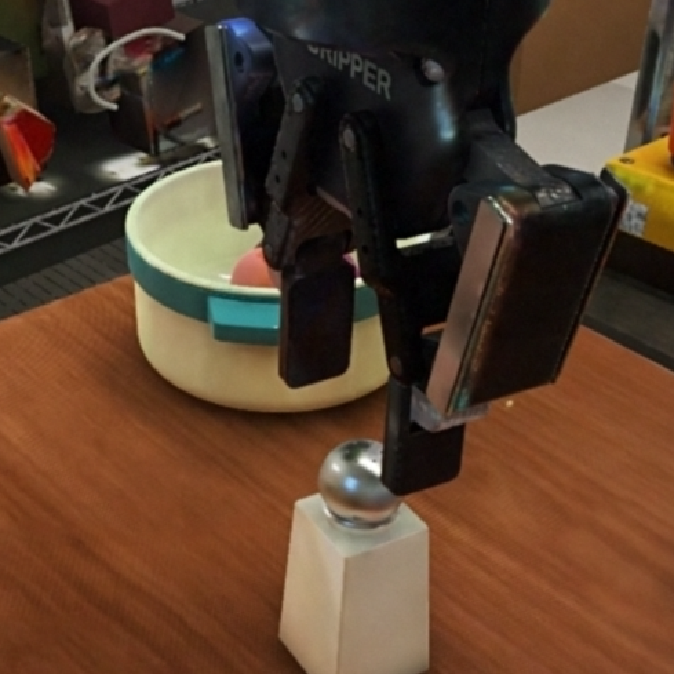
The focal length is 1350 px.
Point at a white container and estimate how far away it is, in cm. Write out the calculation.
Location: (341, 545)
Edges: (286, 574), (428, 574)
Size in the image = 428 − 286 = 142 px
Physical size ≈ 4.4 cm
Distance from the camera = focal length × physical size / size in the image = 1350 × 4.4 / 142 = 41.8 cm
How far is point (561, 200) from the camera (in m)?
0.282
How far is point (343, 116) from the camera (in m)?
0.331
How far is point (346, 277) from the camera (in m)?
0.390
